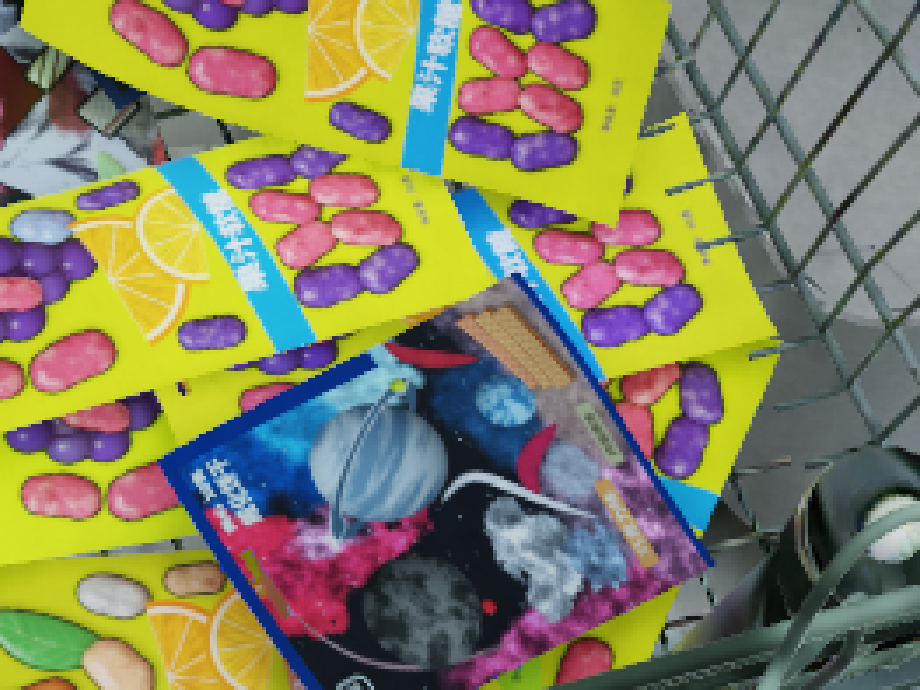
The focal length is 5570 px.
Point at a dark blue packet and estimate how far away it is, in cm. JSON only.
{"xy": [470, 495], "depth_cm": 201.5}
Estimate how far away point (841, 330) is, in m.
2.347
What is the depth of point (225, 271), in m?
2.051
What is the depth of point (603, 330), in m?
2.062
